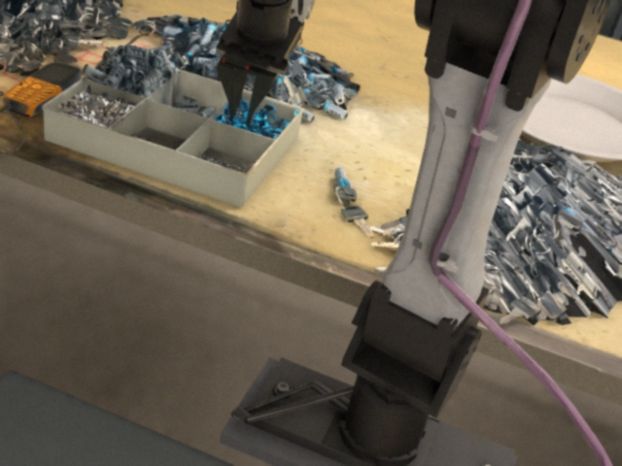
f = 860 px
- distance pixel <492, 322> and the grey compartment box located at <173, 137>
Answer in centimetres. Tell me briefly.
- About 56.1 cm.
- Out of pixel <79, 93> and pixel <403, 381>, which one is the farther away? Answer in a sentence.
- Pixel <79, 93> is deeper.
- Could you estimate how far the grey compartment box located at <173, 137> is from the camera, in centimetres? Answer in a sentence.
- It's about 102.6 cm away.
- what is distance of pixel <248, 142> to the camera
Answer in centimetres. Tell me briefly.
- About 99.7 cm from the camera.
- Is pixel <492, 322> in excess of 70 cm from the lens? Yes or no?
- no
